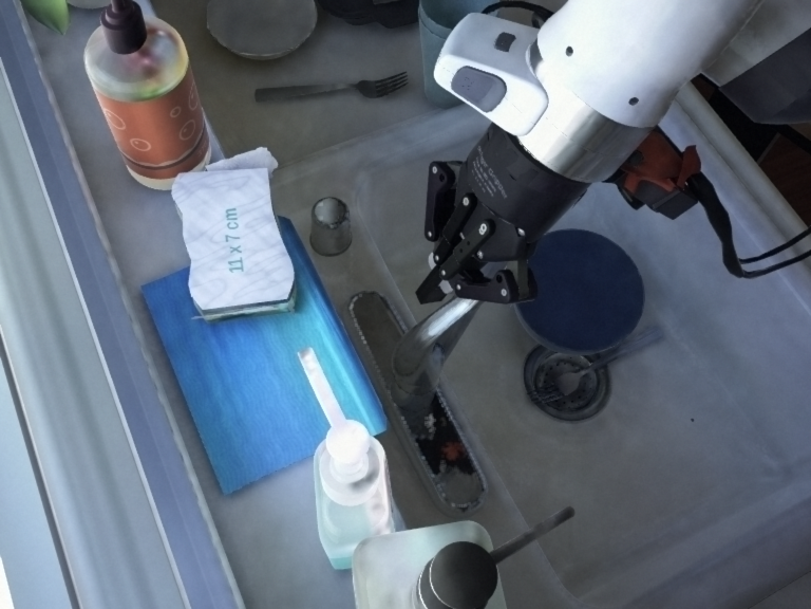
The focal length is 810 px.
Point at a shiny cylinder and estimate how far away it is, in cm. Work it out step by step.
Pixel: (326, 222)
Edge pixels: (310, 226), (350, 226)
Apparent size = 350 − 310 = 40 px
Actual size ≈ 4.2 cm
Distance from the camera = focal length × actual size / apparent size = 810 × 4.2 / 40 = 85.0 cm
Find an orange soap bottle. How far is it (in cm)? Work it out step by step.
Pixel: (155, 99)
Edge pixels: (106, 119), (195, 82)
Apparent size = √((195 − 106)² + (119 − 82)²) = 96 px
Actual size ≈ 6.4 cm
Distance from the camera = focal length × actual size / apparent size = 810 × 6.4 / 96 = 54.0 cm
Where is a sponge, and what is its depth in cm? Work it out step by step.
Pixel: (226, 207)
Edge pixels: (185, 245), (281, 230)
Apparent size = √((281 − 185)² + (245 − 230)²) = 97 px
Actual size ≈ 6.8 cm
Distance from the camera = focal length × actual size / apparent size = 810 × 6.8 / 97 = 56.8 cm
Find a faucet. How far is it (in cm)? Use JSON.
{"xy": [428, 357], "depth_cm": 69.6}
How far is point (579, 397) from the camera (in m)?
1.08
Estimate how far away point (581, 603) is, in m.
0.74
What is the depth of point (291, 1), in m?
1.05
